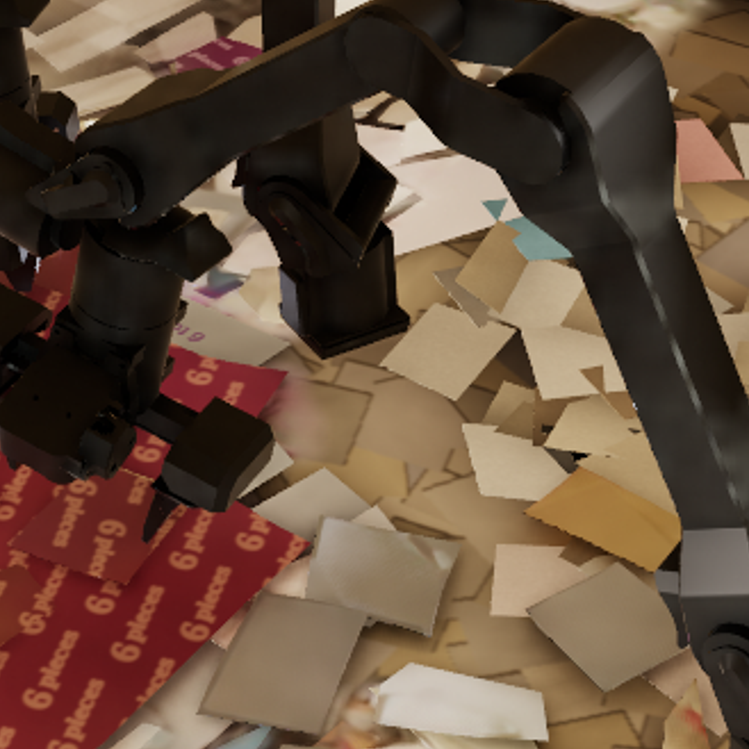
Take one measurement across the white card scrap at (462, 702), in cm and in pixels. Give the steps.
Physical size: about 9.2 cm
Opposite edges: (380, 691), (543, 714)
Size in pixels = sqrt((543 - 380)^2 + (714 - 691)^2) = 165 px
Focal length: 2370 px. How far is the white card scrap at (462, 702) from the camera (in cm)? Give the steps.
Distance from the camera = focal length * physical size / size in pixels = 2370 * 9.2 / 165 = 132.1 cm
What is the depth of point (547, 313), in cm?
160.0
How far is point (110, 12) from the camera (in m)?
2.036
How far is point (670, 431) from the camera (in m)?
1.057
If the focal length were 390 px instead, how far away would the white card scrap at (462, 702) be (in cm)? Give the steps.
Distance from the camera = focal length * physical size / size in pixels = 390 * 9.2 / 165 = 21.7 cm
